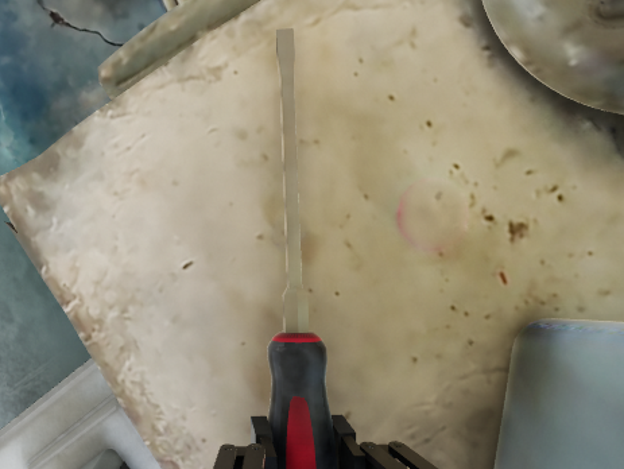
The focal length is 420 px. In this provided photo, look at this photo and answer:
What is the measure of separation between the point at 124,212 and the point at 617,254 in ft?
0.88

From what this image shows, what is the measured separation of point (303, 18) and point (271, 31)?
0.02m

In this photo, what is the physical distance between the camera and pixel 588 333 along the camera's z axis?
22.6 cm

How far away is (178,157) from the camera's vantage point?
0.23m

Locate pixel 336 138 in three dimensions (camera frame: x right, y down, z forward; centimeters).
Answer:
(0.4, -5.2, 25.5)

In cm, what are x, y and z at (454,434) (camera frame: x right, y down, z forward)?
(6.7, 11.0, 25.5)

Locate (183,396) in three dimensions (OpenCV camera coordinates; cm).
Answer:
(-7.7, 9.3, 22.4)

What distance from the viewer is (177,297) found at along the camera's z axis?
228 mm

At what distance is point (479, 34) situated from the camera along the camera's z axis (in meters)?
0.28

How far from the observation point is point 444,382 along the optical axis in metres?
0.26

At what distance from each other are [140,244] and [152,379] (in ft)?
0.26

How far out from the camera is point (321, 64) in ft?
0.84

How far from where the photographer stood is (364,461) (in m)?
0.16

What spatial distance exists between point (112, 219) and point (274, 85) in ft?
0.39

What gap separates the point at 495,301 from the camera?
0.872 ft

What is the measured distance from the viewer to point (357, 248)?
9.93 inches

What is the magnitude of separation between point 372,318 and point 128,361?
0.457 ft

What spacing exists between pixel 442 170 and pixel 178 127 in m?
0.15
